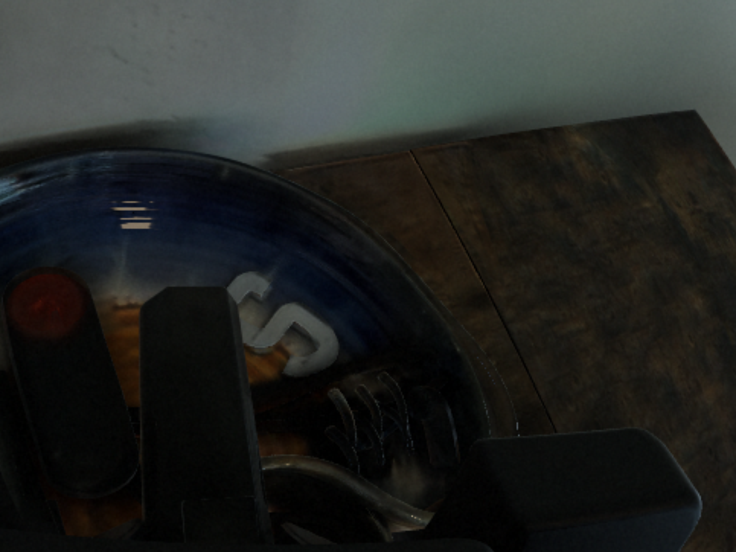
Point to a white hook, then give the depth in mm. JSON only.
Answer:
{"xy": [296, 365], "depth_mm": 293}

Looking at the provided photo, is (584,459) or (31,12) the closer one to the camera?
(584,459)

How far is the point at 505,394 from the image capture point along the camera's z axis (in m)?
0.29

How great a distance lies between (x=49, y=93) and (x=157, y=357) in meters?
0.14

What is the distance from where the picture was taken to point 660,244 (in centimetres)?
47.8

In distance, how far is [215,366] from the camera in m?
0.15

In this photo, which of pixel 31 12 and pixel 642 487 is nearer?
pixel 642 487

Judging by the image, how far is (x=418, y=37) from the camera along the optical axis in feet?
1.02

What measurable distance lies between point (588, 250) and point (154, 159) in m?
0.29

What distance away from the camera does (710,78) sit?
56.2 cm

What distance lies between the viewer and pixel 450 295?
369 millimetres

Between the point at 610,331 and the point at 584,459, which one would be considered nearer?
the point at 584,459

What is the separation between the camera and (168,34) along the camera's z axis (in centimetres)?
23.4

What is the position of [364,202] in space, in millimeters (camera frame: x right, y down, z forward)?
(-1, -41, 375)

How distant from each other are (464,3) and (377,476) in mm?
221

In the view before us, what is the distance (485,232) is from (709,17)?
258 millimetres

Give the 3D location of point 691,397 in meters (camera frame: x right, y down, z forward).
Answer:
(0.222, 0.082, 0.418)

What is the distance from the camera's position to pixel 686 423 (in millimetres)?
405
